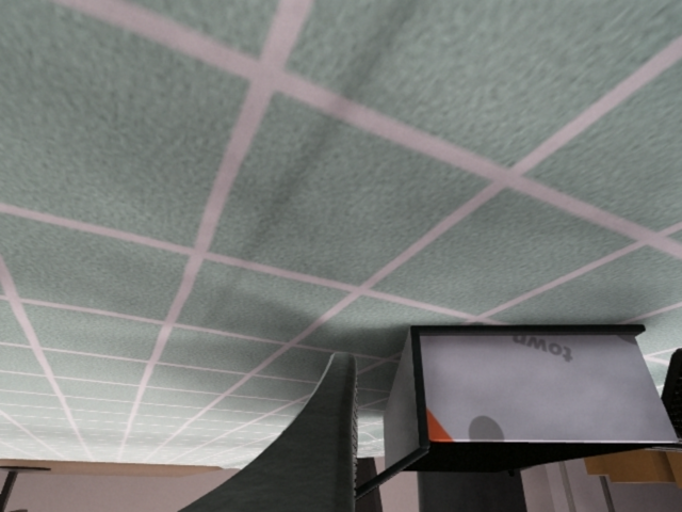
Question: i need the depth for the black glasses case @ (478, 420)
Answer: 109mm

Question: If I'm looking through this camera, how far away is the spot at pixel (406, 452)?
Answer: 132mm

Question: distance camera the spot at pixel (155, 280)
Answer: 97mm

